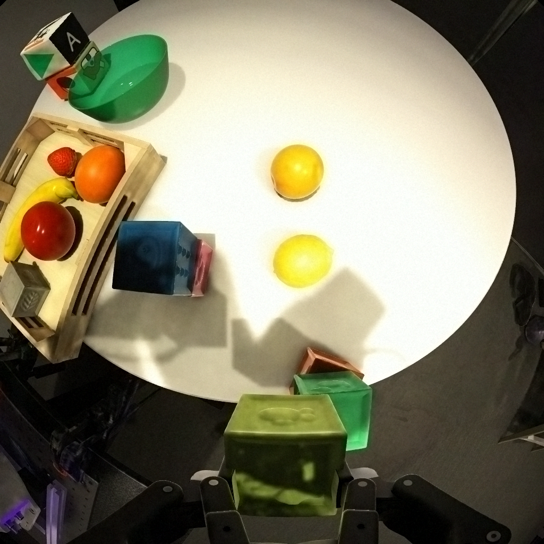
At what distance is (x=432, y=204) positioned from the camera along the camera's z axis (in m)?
0.30

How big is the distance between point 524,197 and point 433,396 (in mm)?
1062

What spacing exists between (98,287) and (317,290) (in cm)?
26.4

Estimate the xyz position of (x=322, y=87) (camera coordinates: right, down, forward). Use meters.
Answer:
(0.076, -0.275, 0.319)

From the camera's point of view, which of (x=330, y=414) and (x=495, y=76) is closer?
(x=330, y=414)

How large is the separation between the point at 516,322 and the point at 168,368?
1.77 m

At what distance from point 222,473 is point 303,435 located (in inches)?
1.59

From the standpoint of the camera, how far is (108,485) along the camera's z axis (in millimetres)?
233

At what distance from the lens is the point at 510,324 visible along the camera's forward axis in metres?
1.06

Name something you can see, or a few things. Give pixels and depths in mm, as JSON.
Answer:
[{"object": "green bowl", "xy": [127, 96], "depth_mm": 229}, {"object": "yellow fruit", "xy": [289, 163], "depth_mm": 247}, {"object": "pink block", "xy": [204, 261], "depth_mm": 271}, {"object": "blue block", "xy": [167, 254], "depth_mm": 183}, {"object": "green toy block", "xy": [282, 440], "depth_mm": 96}]

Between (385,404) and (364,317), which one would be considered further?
(385,404)

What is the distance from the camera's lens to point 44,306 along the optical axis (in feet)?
0.89

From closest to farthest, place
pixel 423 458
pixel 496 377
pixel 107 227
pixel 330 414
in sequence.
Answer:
pixel 330 414 < pixel 107 227 < pixel 423 458 < pixel 496 377

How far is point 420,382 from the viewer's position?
1.00m

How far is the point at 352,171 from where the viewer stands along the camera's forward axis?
0.999ft

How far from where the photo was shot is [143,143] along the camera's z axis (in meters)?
0.25

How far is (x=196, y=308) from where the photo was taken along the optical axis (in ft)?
0.93

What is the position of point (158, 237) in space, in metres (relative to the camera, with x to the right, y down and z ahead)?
(-0.086, -0.026, 0.184)
